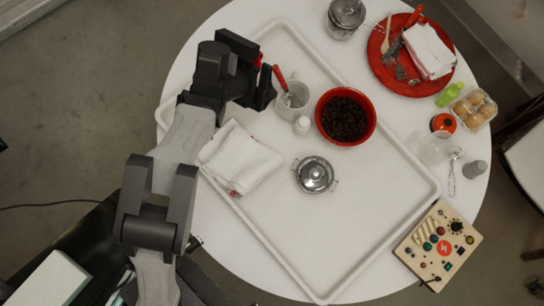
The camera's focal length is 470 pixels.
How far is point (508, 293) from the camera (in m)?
1.97
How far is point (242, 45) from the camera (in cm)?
85.3
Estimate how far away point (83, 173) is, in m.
1.88
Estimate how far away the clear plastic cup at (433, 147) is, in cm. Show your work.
Actual size: about 8.8 cm
Edge pixels: (433, 131), (434, 165)
Apparent size = sqrt((434 - 433)^2 + (165 - 131)^2) = 34 px
Distance from the camera = focal length * actual size / apparent size = 470 * 8.8 / 34 = 121.6 cm
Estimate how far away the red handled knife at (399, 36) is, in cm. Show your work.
Actual size: about 20.3 cm
Edge pixels: (383, 61), (422, 5)
Apparent size = sqrt((422 - 383)^2 + (61 - 5)^2) = 68 px
Distance from the camera = focal length * actual size / apparent size = 470 * 20.3 / 68 = 140.3 cm
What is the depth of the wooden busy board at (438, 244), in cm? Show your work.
Actual size: about 19.8 cm
Edge pixels: (413, 274), (462, 217)
Apparent size = sqrt((462 - 413)^2 + (274 - 217)^2) = 75 px
Distance from the camera = focal length * actual size / apparent size = 470 * 19.8 / 75 = 124.1 cm
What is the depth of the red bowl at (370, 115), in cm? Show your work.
Actual size: about 16.2 cm
Edge pixels: (323, 94), (367, 139)
Apparent size = sqrt((367 - 323)^2 + (139 - 94)^2) = 63 px
Distance from the camera = focal length * actual size / apparent size = 470 * 16.2 / 63 = 120.9 cm
